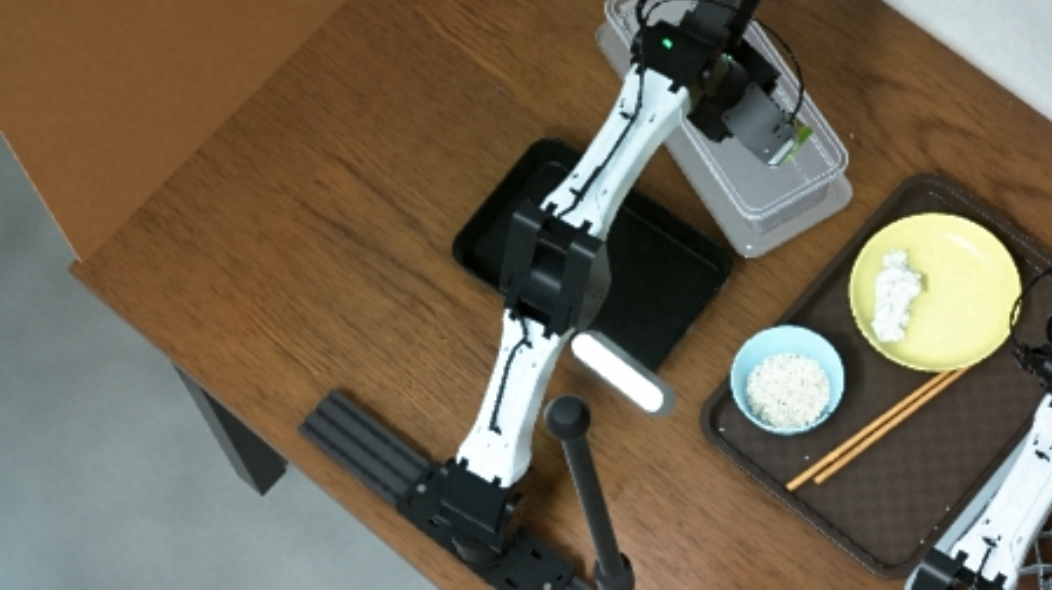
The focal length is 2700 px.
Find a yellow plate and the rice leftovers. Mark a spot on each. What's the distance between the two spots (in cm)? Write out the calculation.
Yellow plate: pixel (957, 286), depth ≈ 297.3 cm
Rice leftovers: pixel (783, 396), depth ≈ 292.1 cm
Gap in the image plane ≈ 22.7 cm
Depth gap = 297.3 − 292.1 = 5.2 cm
Distance = √(gap in the image plane² + depth gap²) = √(22.7² + 5.2²) = 23.3 cm
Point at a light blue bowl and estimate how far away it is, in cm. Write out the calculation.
Pixel: (811, 347)
Opposite edges: (749, 341), (824, 416)
Size in the image = √((824 − 749)² + (416 − 341)²) = 106 px
Actual size ≈ 11.5 cm
Depth = focal length × actual size ÷ size in the image = 2700 × 11.5 ÷ 106 = 292.9 cm
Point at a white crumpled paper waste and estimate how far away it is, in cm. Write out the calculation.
Pixel: (903, 286)
Opposite edges: (878, 337), (907, 257)
Size in the image = √((907 − 878)² + (337 − 257)²) = 85 px
Actual size ≈ 9.8 cm
Depth = focal length × actual size ÷ size in the image = 2700 × 9.8 ÷ 85 = 311.3 cm
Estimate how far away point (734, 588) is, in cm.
286.5
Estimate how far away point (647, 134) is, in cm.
261.3
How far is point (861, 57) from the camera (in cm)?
310.3
